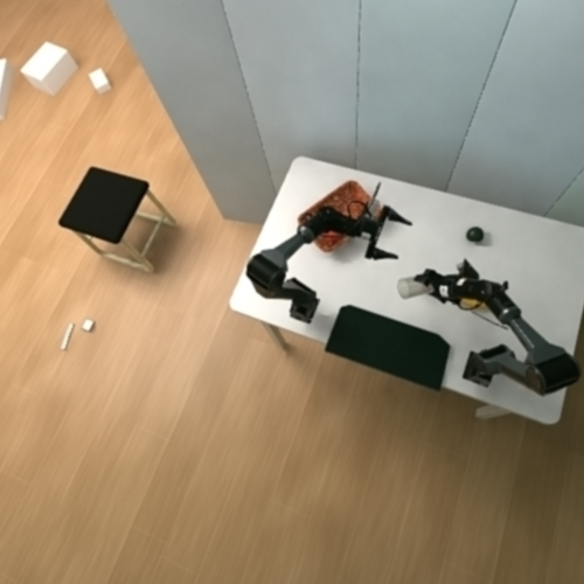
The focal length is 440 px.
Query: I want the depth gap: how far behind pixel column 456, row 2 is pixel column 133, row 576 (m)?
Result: Roughly 0.90 meters
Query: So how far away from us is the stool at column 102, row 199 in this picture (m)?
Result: Roughly 2.28 meters
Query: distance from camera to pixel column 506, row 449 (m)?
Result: Roughly 2.08 meters
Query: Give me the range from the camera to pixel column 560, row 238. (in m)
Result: Roughly 1.61 meters
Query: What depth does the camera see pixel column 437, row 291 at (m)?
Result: Roughly 1.30 meters
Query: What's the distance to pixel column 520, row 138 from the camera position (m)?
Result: Roughly 1.52 meters
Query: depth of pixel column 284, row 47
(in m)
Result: Roughly 1.41 meters
